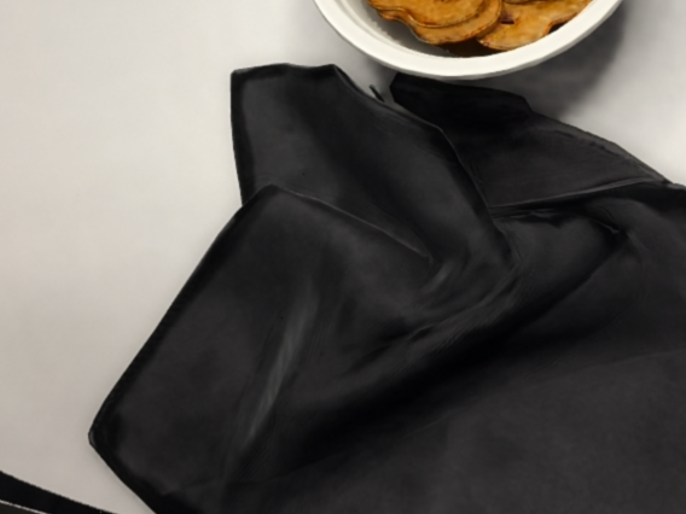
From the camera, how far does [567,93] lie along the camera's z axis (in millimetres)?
549

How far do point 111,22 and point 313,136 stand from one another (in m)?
0.130

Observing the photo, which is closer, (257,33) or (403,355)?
(403,355)

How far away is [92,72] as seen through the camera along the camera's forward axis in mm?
619

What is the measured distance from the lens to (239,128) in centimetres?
58.6

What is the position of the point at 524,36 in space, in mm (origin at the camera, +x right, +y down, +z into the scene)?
(77, -93, 523)

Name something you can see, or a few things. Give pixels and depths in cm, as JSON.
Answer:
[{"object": "black cloth", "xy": [387, 308], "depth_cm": 53.8}]

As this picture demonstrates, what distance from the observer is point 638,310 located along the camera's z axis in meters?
0.513

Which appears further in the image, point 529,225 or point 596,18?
point 529,225

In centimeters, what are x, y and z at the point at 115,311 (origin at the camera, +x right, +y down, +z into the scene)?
(-10.5, 2.5, 58.1)

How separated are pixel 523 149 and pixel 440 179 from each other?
0.038 metres

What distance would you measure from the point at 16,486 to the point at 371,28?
998mm

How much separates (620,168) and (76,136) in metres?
0.262

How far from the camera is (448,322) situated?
53.0 cm

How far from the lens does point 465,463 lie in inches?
20.34

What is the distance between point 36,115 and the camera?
2.038 feet

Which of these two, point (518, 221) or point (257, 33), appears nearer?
point (518, 221)

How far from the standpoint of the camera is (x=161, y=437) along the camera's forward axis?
0.556m
